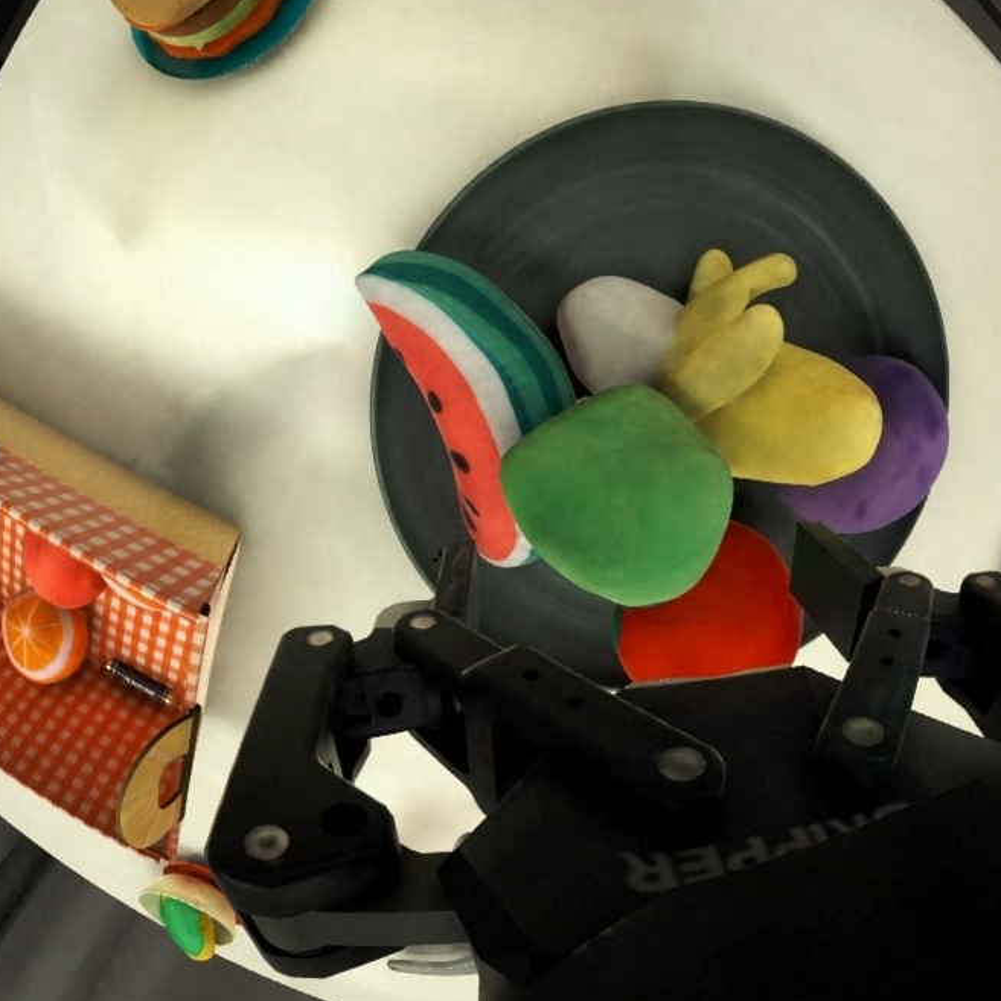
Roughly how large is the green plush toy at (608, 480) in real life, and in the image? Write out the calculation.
True size ≈ 6.2 cm
Edge pixels: (550, 419), (700, 578)
Size in pixels = sqrt((700 - 550)^2 + (578 - 419)^2) = 219 px
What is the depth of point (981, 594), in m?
0.096
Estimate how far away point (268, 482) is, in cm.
27.5
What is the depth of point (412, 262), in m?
0.196
